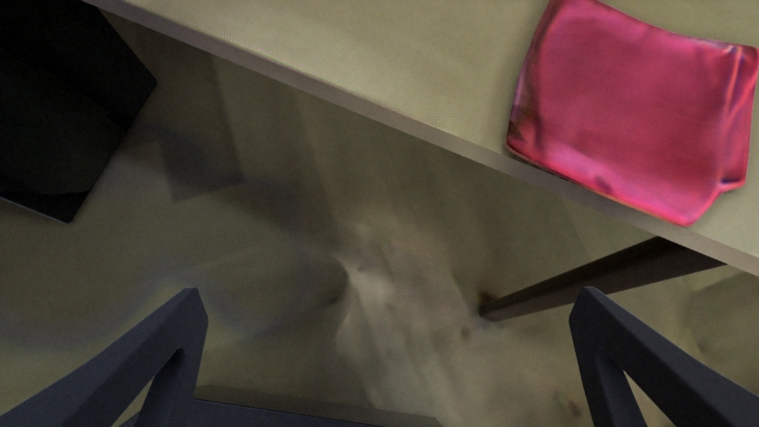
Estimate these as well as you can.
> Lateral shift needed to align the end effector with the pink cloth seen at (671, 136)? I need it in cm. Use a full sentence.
The left/right gap between the gripper fingers and the pink cloth seen at (671, 136) measures 20.0 cm right.
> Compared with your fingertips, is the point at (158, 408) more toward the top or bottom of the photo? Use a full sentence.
The point at (158, 408) is nearer the bottom of the photo than the fingertips.
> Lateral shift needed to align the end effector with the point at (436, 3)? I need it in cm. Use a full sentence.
The left/right gap between the gripper fingers and the point at (436, 3) measures 4.3 cm right.
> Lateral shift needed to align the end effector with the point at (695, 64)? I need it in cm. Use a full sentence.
The left/right gap between the gripper fingers and the point at (695, 64) measures 22.9 cm right.
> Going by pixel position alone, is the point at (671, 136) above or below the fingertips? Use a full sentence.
In the frame, the point at (671, 136) is above the fingertips.
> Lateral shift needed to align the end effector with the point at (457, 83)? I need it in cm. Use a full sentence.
The left/right gap between the gripper fingers and the point at (457, 83) measures 5.6 cm right.
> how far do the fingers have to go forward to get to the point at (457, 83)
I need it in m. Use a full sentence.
For the fingertips to be even with the point at (457, 83), the arm must advance 0.242 m.
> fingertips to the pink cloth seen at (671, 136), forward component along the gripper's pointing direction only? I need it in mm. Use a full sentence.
Measured along the approach axis, the fingertips are short of the pink cloth seen at (671, 136) by 195 mm.
